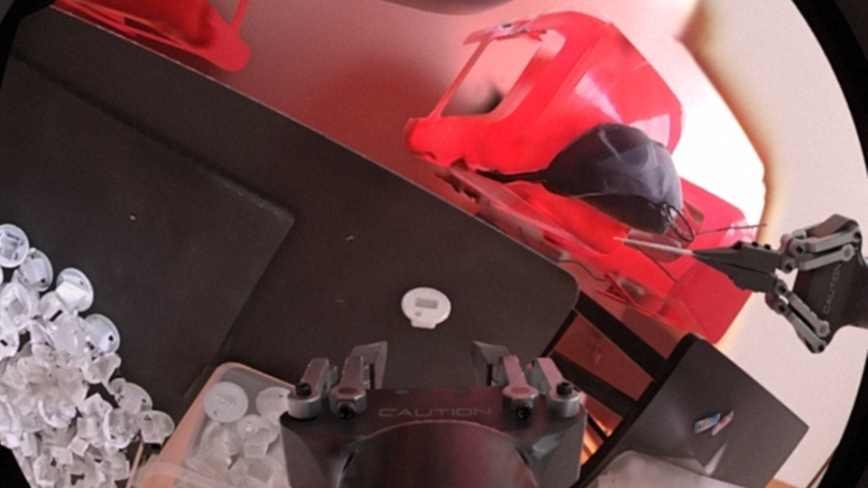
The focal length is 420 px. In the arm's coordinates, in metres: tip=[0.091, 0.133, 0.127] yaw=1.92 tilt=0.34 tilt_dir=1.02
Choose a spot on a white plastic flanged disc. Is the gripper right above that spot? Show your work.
White plastic flanged disc: at (428, 306)
Going straight down, the gripper lands at: (406, 296)
Error right in the picture ≈ 0.016 m
Error up in the picture ≈ -0.009 m
Picture right, in the arm's axes = (cos(yaw), sin(yaw)) = (cos(1.92), sin(1.92)) = (-0.342, 0.940)
Picture up, in the arm's axes = (-sin(yaw), cos(yaw)) = (-0.940, -0.342)
Move = error right * picture right + error up * picture up = 0.016 * (-0.342, 0.940) + (-0.009) * (-0.940, -0.342) = (0.003, 0.018) m
New position = tip + move = (0.091, 0.133) + (0.003, 0.018) = (0.094, 0.151) m
Distance to move = sqrt(0.003^2 + 0.018^2) = 0.018 m
Lined up (within 0.02 m)? 0.018 < 0.02, so yes
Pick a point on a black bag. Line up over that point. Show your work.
Black bag: at (608, 180)
Going straight down, the gripper lands at: (406, 296)
Error right in the picture ≈ 0.330 m
Error up in the picture ≈ 0.041 m
Picture right, in the arm's axes = (cos(yaw), sin(yaw)) = (cos(1.92), sin(1.92)) = (-0.342, 0.940)
Picture up, in the arm's axes = (-sin(yaw), cos(yaw)) = (-0.940, -0.342)
Move = error right * picture right + error up * picture up = 0.330 * (-0.342, 0.940) + 0.041 * (-0.940, -0.342) = (-0.151, 0.296) m
New position = tip + move = (0.091, 0.133) + (-0.151, 0.296) = (-0.060, 0.429) m
Distance to move = sqrt((-0.151)^2 + 0.296^2) = 0.332 m
Lined up before moving (within 0.02 m)? 0.332 >= 0.02, so no
